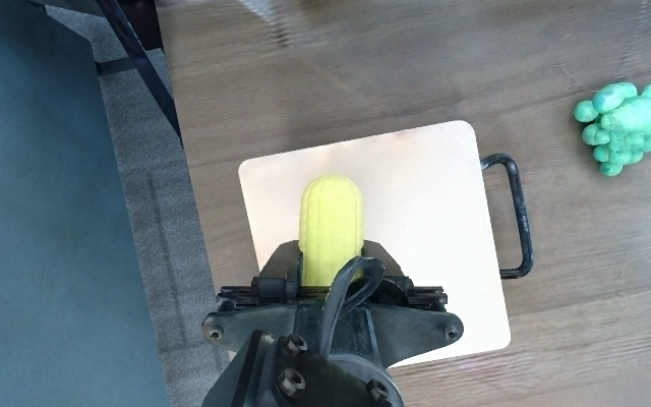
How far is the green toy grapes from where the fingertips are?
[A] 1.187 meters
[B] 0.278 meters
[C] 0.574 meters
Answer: B
